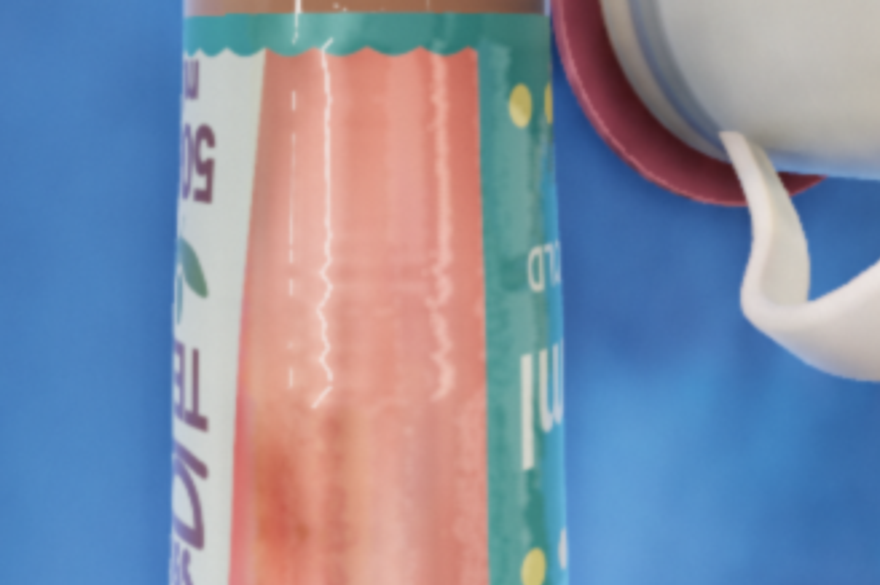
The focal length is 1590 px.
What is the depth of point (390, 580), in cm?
22.9
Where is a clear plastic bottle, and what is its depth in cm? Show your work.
Location: (312, 250)
Opposite edges: (177, 225), (557, 225)
Apparent size = 557 - 177 = 380 px
True size ≈ 5.8 cm
Depth = focal length × true size / apparent size = 1590 × 5.8 / 380 = 24.3 cm
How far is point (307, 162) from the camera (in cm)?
22.9
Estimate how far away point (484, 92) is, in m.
0.233
